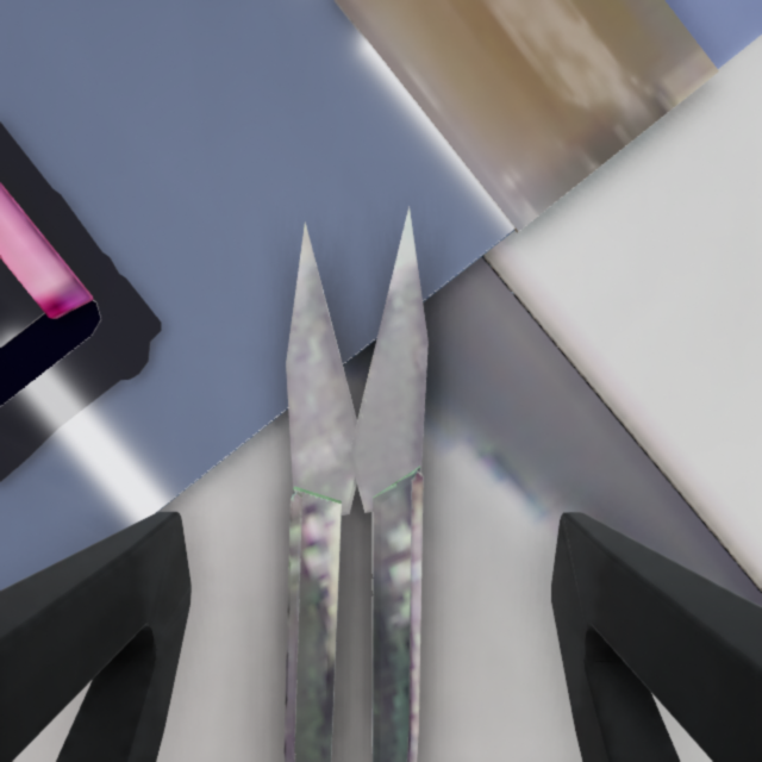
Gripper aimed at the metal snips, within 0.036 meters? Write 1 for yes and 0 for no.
1

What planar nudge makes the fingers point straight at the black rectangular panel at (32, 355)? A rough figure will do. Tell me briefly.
Just 0.05 meters left and 0.02 meters up.

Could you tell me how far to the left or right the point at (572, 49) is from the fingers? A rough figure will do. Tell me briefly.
Close to 0.03 meters right.

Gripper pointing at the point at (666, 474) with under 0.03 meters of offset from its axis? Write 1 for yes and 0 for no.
0

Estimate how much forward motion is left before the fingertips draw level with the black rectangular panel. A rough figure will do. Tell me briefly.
0.02 meters more.

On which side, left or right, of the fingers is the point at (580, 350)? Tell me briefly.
Right, no doubt.

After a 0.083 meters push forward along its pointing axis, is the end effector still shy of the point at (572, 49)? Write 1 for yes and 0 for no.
0

